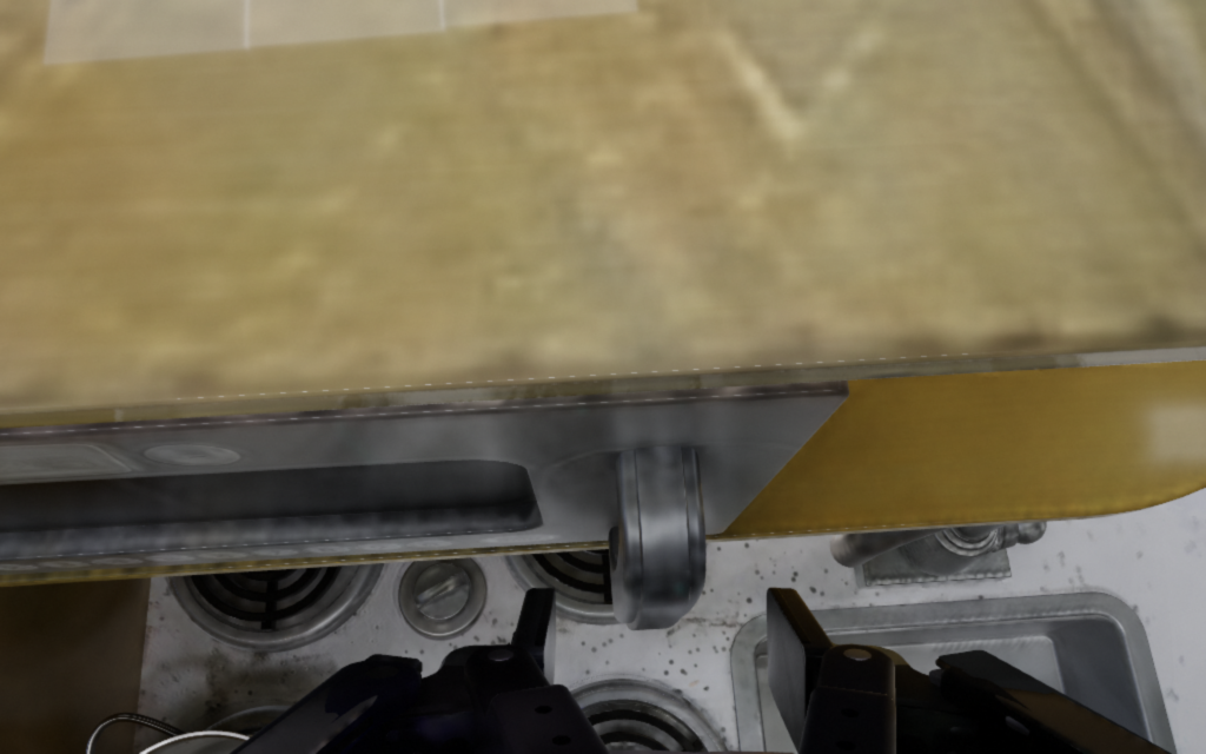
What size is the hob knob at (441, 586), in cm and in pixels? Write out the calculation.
Physical size ~ 3.4 cm
Edge pixels: (441, 563), (441, 621)
Size in pixels = 621 - 563 = 58 px
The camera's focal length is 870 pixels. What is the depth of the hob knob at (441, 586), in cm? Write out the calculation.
Depth = focal length * physical size / size in pixels = 870 * 3.4 / 58 = 51.0 cm
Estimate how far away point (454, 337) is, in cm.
13.6
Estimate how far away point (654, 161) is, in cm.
14.7
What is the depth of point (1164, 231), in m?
0.143
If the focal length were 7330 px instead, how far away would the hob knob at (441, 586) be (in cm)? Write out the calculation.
Depth = focal length * physical size / size in pixels = 7330 * 3.4 / 58 = 429.7 cm
